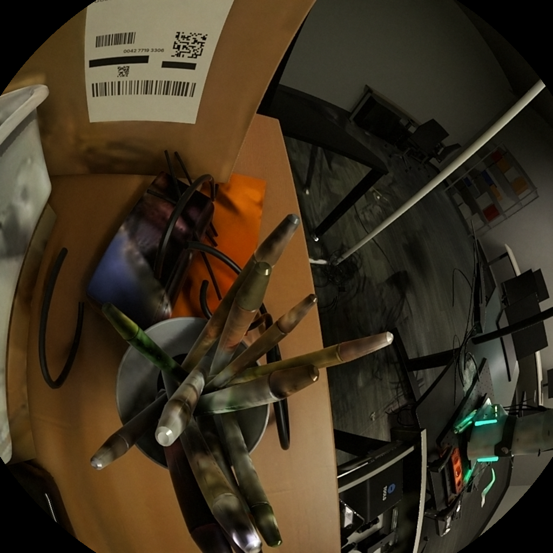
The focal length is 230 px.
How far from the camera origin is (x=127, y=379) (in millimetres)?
86

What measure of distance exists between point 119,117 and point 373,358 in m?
1.629

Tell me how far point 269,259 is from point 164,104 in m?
0.188

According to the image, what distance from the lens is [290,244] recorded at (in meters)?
0.254

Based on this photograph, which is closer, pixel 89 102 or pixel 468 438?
pixel 89 102

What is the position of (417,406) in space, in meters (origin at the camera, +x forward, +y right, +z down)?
(0.383, 0.316, 0.293)

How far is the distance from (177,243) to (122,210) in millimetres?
90

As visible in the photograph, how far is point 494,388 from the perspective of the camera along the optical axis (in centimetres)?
54.3

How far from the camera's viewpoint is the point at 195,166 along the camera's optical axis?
0.723ft

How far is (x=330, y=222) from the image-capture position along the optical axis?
1.393 metres

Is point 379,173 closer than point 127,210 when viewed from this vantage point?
No

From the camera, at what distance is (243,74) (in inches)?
5.10

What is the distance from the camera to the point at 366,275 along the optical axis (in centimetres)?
164.8

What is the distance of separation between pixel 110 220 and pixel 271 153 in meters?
0.247

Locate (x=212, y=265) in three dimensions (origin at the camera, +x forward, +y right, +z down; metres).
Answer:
(0.207, -0.060, -0.010)

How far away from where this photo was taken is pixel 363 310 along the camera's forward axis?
1.500m
